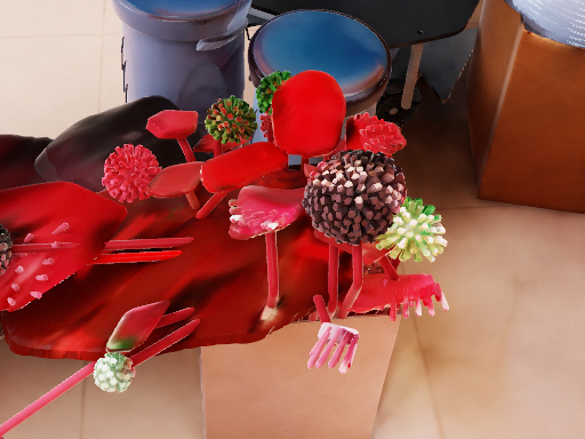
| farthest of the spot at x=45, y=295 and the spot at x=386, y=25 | The spot at x=386, y=25. |
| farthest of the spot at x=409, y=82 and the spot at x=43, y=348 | The spot at x=409, y=82. |
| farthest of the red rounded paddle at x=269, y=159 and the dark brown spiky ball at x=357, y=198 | The red rounded paddle. |
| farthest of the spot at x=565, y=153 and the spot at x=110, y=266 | The spot at x=565, y=153. |
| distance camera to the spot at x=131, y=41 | 1.54 m. |
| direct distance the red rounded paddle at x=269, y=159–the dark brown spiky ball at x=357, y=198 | 0.24 m. |
